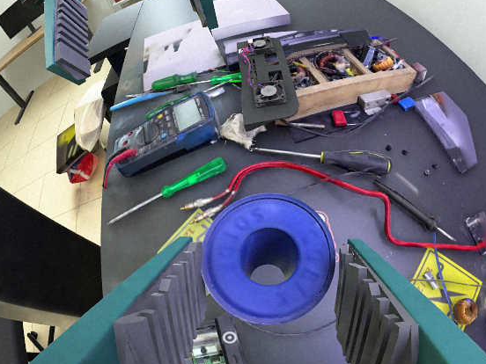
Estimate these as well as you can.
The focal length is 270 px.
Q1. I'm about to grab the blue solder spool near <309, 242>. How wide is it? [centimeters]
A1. 3.9 cm

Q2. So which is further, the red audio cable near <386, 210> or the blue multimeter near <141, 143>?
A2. the blue multimeter

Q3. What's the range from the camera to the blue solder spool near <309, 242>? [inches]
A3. 3.1 in

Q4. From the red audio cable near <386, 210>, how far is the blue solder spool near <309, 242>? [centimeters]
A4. 23.5 cm

